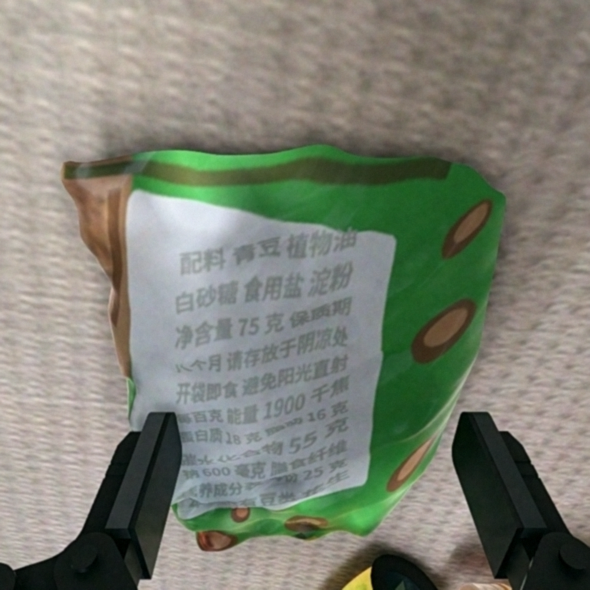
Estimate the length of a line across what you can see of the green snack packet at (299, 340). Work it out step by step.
Real size ≈ 10.9 cm
Endpoints: (117, 358), (483, 322)
Apparent size = √((483 - 117)² + (358 - 322)²) = 368 px
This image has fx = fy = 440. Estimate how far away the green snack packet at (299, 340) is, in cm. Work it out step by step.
Distance = focal length × real size / apparent size = 440 × 10.9 / 368 = 13.0 cm
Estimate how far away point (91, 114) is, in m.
0.121
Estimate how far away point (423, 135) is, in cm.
12.4
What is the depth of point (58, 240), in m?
0.141
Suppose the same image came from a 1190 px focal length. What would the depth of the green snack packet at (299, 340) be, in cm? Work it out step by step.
Distance = focal length × real size / apparent size = 1190 × 10.9 / 368 = 35.2 cm
